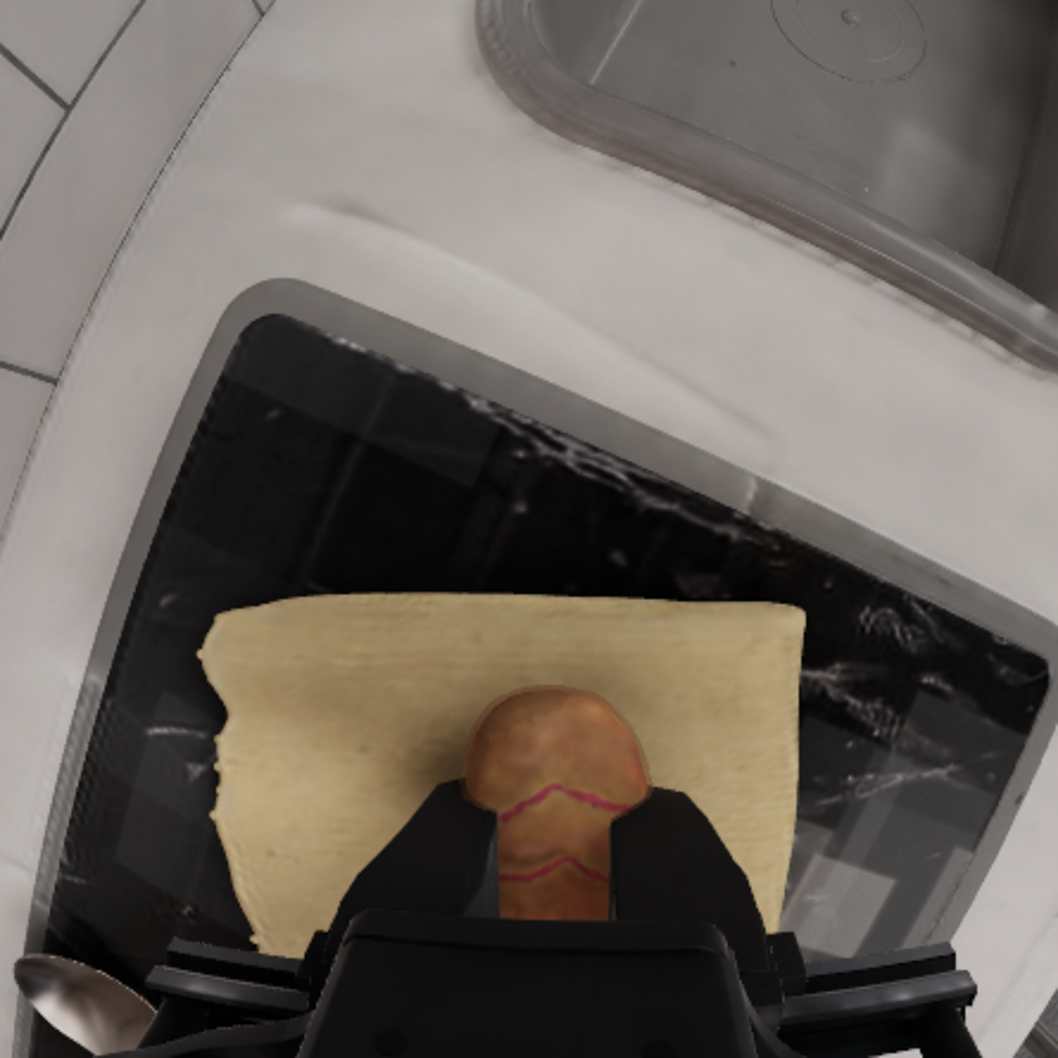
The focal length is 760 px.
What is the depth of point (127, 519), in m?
0.14
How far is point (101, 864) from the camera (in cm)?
13.4
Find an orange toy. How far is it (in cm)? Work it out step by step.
Location: (529, 773)
Edge pixels: (470, 802), (644, 802)
Apparent size = 644 - 470 = 174 px
Real size: about 2.5 cm
Distance = focal length * real size / apparent size = 760 * 2.5 / 174 = 10.9 cm
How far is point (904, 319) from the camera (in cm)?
14.5
